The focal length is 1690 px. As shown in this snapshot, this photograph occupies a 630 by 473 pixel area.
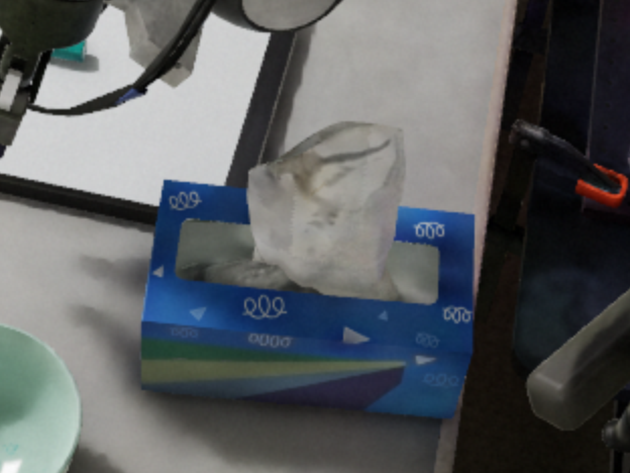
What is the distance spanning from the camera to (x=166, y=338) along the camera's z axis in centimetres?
116.0

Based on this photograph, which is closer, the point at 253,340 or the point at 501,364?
the point at 253,340

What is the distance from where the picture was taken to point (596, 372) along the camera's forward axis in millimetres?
862

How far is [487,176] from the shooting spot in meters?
1.357

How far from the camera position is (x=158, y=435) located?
119.8 cm

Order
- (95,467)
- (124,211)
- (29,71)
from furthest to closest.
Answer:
(124,211)
(95,467)
(29,71)

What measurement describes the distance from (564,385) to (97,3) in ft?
1.358

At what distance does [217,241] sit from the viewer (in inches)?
48.54

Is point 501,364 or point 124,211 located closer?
point 124,211

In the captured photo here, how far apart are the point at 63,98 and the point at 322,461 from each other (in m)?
0.370

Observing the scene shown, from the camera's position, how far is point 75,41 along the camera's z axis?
1.102 m

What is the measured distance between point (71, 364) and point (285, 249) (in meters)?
0.185

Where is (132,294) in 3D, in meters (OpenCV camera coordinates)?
(-0.135, 0.042, 1.265)

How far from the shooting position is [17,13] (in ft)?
3.530

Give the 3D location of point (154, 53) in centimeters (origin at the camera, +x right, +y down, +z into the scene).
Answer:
(-9.9, -11.3, 105.7)

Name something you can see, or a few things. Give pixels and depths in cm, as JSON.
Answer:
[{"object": "blue tissue box", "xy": [376, 348], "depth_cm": 115.3}]

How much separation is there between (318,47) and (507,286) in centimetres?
86.8

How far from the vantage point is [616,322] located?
881 mm
